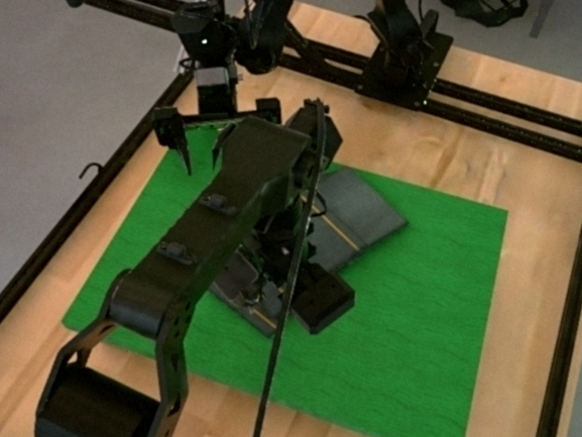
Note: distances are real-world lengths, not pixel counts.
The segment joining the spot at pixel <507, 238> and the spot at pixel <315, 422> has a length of 413 millimeters.
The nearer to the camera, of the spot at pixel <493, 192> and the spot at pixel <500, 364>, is the spot at pixel <500, 364>.
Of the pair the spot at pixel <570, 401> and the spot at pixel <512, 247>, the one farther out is the spot at pixel <512, 247>.
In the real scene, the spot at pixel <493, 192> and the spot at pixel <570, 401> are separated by 345 millimeters, point to point.
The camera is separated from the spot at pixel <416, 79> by 1070 millimeters.
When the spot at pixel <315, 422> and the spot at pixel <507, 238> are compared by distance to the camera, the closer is the spot at pixel <315, 422>.
